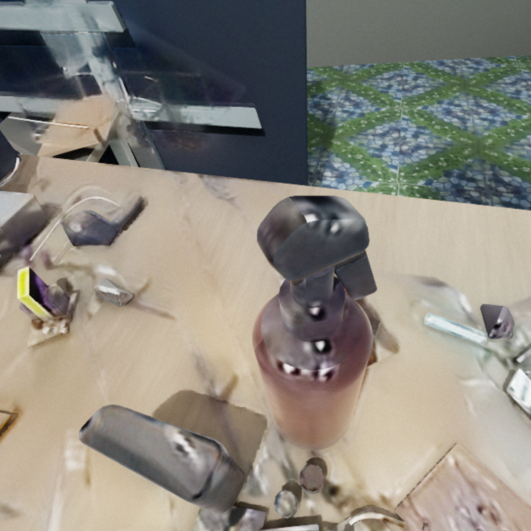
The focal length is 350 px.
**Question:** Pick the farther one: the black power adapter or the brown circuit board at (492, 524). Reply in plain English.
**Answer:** My answer is the brown circuit board.

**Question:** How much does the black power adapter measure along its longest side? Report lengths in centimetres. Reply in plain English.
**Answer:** Estimated 10.1 centimetres.

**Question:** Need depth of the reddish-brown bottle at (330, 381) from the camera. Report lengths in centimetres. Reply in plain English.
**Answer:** Somewhere near 15.6 centimetres.

